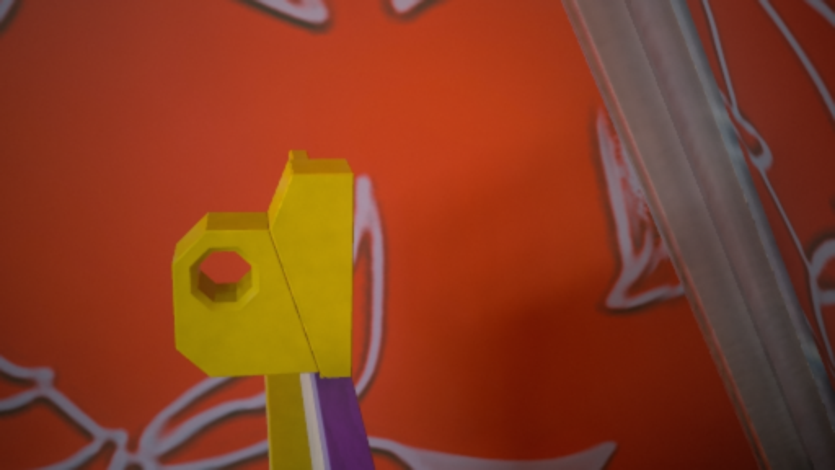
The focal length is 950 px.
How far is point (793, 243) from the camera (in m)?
0.334
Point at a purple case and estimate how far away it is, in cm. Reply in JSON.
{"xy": [296, 273], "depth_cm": 17.1}
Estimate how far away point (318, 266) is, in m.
0.171
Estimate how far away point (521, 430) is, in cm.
41.6
